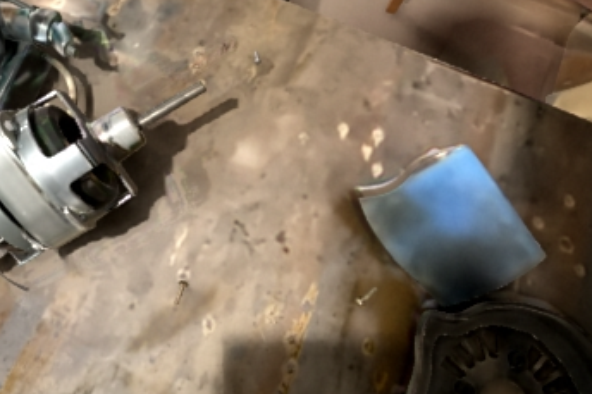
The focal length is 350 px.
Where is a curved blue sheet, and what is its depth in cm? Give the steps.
Location: (431, 221)
Edge pixels: (399, 264), (504, 194)
Apparent span = √((504 - 399)² + (264 - 194)²) = 126 px
Real span ≈ 8.2 cm
Depth = focal length × real span / apparent span = 350 × 8.2 / 126 = 22.8 cm
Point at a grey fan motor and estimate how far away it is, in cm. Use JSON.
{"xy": [14, 202], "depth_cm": 16.5}
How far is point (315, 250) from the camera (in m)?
0.230
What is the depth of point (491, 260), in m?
0.209
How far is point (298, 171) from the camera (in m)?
0.245
